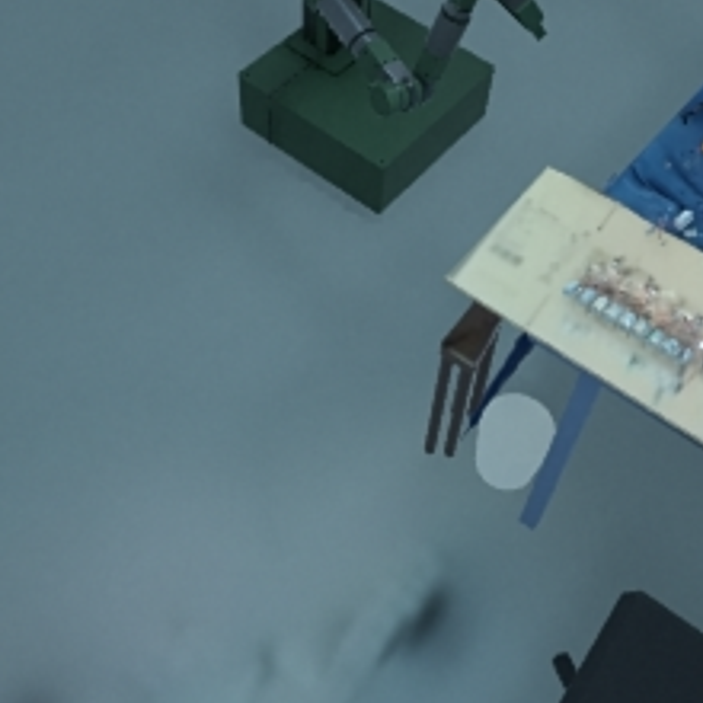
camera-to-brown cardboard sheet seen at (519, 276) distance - 1.77 metres
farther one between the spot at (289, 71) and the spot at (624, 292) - the spot at (289, 71)
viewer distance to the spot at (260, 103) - 2.72 metres
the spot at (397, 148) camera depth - 2.58 metres
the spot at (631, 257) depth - 1.80 metres
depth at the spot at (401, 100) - 1.89 metres
